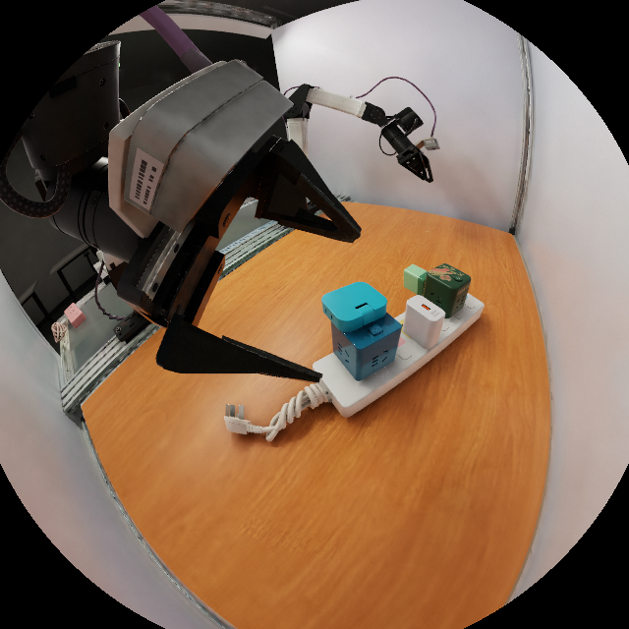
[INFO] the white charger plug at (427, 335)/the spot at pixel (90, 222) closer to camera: spot at pixel (90, 222)
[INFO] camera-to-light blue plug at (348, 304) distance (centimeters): 25.9
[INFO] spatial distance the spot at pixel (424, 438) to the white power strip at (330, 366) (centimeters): 14.5
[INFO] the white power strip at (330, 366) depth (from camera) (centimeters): 29.2
